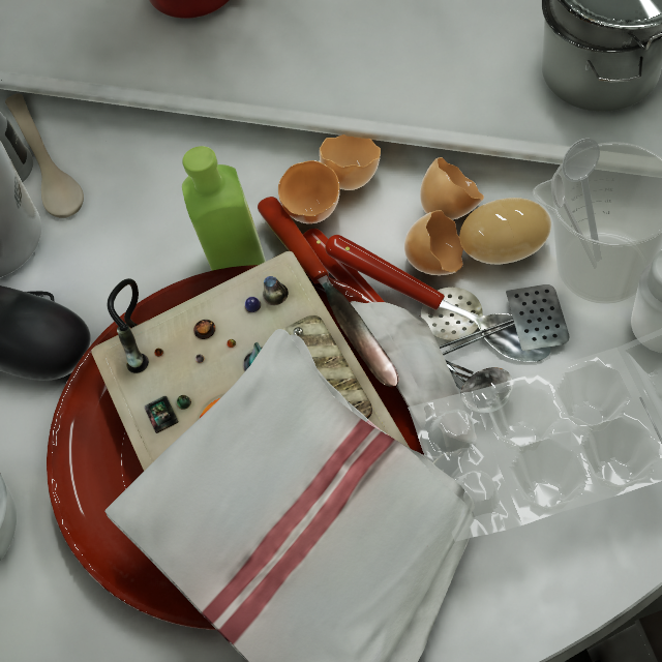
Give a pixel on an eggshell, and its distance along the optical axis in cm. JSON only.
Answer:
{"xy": [304, 184], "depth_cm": 84.7}

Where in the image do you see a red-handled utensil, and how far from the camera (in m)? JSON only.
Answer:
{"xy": [364, 264], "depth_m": 0.790}

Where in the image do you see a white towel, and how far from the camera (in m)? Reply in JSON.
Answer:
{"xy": [329, 499], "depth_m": 0.659}

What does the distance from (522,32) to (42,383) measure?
45.9 centimetres

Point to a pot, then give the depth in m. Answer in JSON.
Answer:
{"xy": [607, 67], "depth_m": 0.819}

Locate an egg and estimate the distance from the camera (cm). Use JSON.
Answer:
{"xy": [518, 223], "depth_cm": 77.5}

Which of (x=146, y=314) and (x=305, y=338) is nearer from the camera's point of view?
(x=305, y=338)

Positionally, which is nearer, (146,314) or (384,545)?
(384,545)

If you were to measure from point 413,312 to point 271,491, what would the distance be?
7.68 inches

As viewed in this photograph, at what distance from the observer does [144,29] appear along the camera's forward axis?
959 millimetres

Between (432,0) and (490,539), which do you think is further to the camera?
(432,0)

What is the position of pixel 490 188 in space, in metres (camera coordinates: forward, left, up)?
(0.844, -0.117, 0.104)

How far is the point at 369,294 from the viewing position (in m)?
0.798

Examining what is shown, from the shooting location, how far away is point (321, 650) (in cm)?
63.5

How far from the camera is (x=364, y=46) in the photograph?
922mm

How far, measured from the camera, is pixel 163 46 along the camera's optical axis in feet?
3.107

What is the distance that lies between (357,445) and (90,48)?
46.9cm

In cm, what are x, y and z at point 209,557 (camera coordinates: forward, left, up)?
(65.3, 6.9, -12.8)

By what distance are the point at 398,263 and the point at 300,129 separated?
0.131 meters

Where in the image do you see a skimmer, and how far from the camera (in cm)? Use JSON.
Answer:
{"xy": [425, 309], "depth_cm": 79.3}

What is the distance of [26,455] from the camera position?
775 mm

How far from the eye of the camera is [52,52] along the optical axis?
3.142 ft

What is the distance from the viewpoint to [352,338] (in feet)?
2.464
